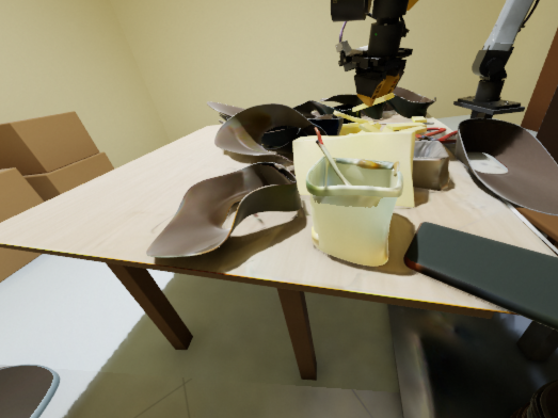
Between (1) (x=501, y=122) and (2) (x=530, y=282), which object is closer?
(2) (x=530, y=282)

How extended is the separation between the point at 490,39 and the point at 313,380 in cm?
111.2

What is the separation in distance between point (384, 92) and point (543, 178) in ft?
0.995

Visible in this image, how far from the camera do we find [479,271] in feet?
0.596

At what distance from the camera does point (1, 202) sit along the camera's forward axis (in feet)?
4.205

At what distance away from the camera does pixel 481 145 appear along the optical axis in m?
0.379

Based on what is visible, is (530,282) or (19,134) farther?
(19,134)

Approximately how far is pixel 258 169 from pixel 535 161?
0.443 m

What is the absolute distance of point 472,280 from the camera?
176mm

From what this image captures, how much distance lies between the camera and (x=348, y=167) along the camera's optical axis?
281 mm

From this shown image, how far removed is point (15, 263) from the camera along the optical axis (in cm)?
133.3

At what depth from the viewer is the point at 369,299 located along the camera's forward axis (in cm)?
20.8

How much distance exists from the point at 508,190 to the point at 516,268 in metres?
0.164

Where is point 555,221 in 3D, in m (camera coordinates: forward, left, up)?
(0.587, -0.824, -0.035)

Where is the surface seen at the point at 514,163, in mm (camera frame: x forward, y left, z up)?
(324, -389, 75)

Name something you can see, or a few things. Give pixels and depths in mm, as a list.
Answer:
- pale yellow-green pot [359, 231]: 211 mm
- black phone [498, 267]: 181 mm

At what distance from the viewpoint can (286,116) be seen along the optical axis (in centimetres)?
48.0

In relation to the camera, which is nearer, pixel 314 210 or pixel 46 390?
pixel 314 210
